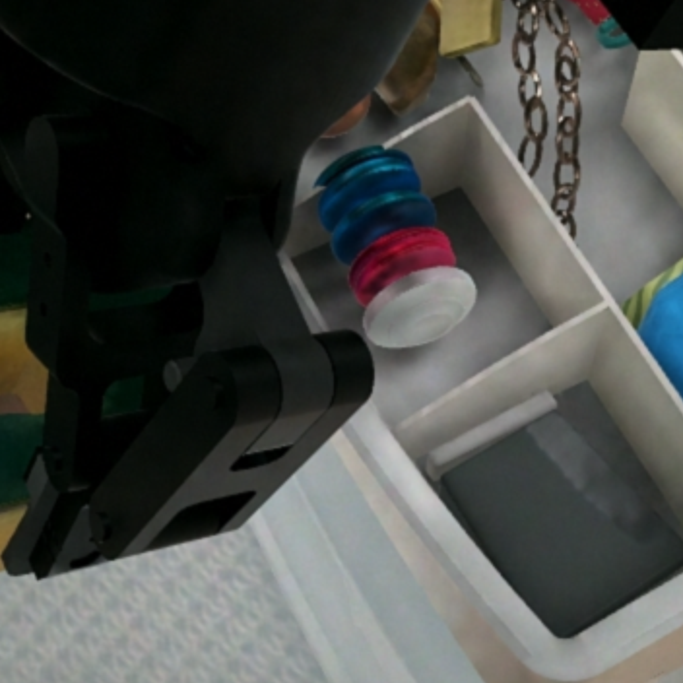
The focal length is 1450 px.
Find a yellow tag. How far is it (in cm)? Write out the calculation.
Location: (484, 12)
Edge pixels: (442, 7), (500, 27)
Size in pixels = √((500 − 442)² + (27 − 7)²) = 61 px
Real size ≈ 1.5 cm
Depth = focal length × real size ÷ size in pixels = 1450 × 1.5 ÷ 61 = 35.7 cm
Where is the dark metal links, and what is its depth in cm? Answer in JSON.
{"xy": [538, 138], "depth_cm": 32.0}
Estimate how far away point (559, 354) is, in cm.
30.6
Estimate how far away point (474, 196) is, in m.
0.345
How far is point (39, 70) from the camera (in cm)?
23.8
